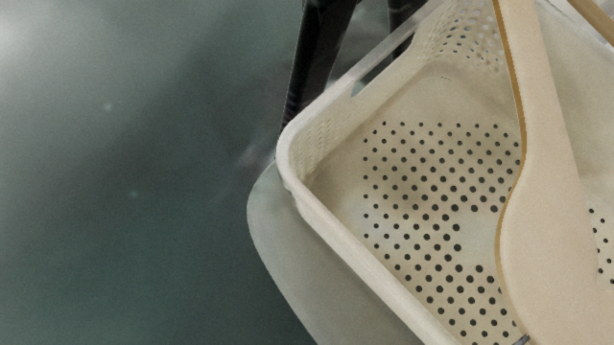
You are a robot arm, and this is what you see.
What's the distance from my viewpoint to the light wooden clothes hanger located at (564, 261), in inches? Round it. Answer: 8 inches
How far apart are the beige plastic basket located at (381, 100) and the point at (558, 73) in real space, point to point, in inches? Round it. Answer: 6 inches
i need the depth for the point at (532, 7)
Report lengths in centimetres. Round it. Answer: 27 centimetres
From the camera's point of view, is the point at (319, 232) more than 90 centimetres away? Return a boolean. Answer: false
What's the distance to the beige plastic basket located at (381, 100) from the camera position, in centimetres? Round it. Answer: 46 centimetres
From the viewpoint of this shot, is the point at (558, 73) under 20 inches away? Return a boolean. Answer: true
